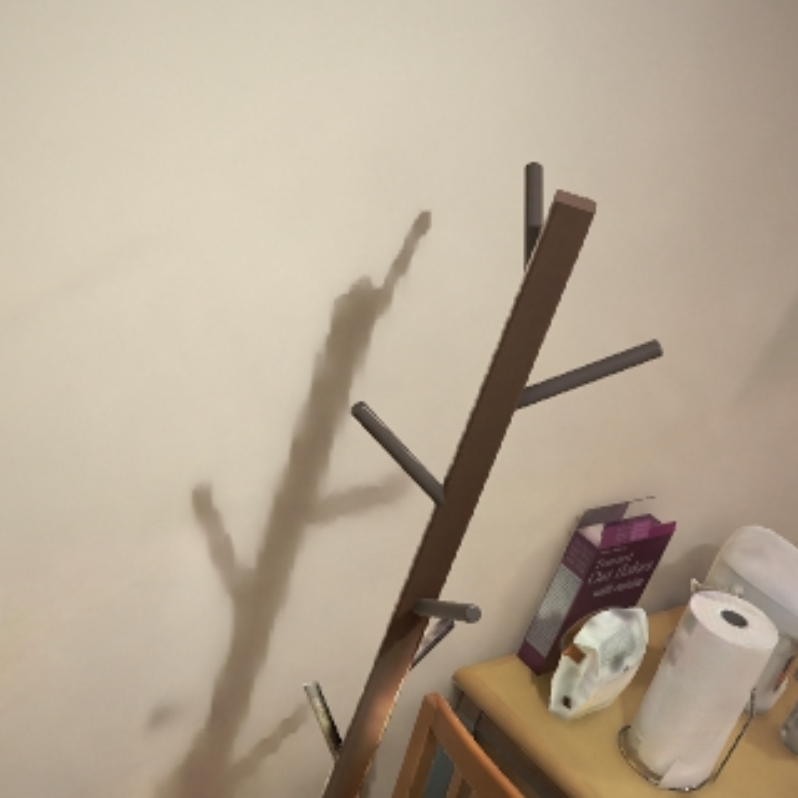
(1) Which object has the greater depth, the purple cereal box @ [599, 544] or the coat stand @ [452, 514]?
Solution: The purple cereal box
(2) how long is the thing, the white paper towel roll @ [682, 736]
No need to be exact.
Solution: 0.3 m
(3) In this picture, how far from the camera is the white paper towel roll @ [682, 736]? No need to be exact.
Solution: 2.3 m
